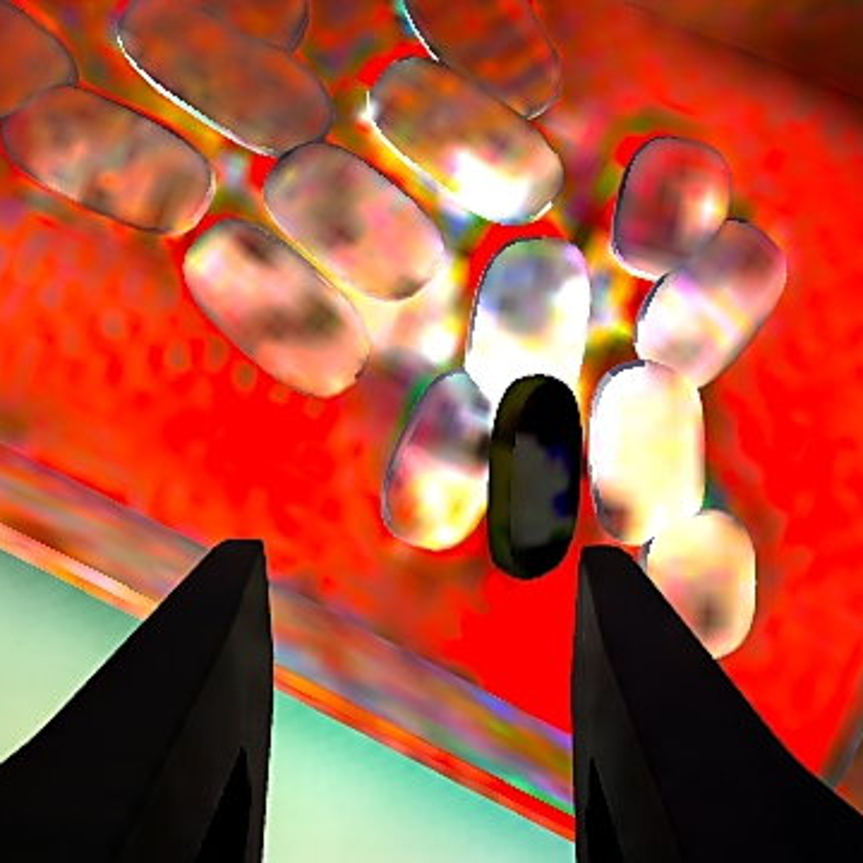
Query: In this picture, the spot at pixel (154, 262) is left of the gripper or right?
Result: left
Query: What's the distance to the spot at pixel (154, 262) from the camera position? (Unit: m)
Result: 0.170
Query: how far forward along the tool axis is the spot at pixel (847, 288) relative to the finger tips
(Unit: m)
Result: 0.058
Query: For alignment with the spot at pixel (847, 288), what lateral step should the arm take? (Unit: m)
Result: 0.042 to the right
